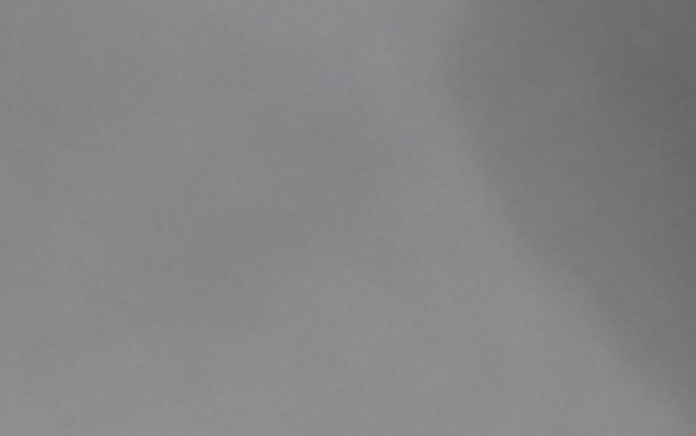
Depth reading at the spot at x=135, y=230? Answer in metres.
Its depth is about 0.256 m.
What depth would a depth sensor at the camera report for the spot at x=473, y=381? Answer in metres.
0.265 m from the camera.
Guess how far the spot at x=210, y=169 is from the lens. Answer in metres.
It's roughly 0.256 m from the lens.
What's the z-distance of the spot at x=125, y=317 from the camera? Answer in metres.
I'd say 0.258 m.
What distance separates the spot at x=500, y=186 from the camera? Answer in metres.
It's about 0.260 m away.
